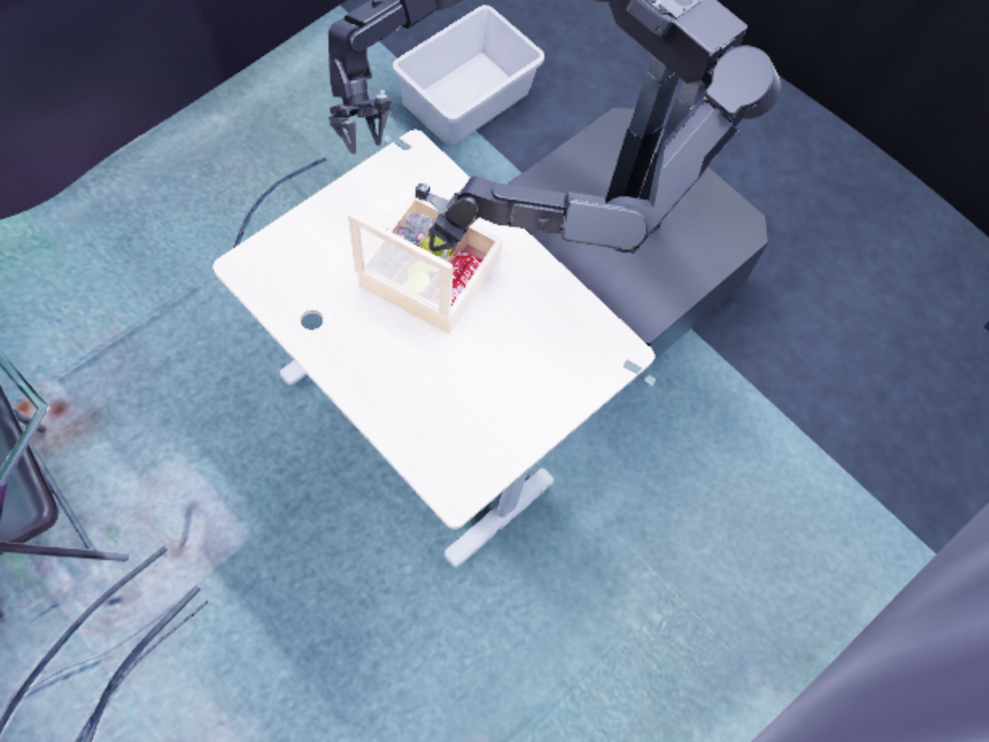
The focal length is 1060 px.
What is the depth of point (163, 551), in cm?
262.4
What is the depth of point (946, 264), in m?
3.27
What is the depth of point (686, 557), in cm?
276.9
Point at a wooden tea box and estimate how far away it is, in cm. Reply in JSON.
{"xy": [426, 282], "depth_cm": 212.2}
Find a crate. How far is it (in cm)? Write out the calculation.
Pixel: (450, 61)
Endpoints: (410, 112), (523, 34)
Span in pixels = sqrt((523 - 410)^2 + (112 - 34)^2) = 137 px
Real span ≈ 42.1 cm
Depth = focal length * real span / span in pixels = 1060 * 42.1 / 137 = 325.7 cm
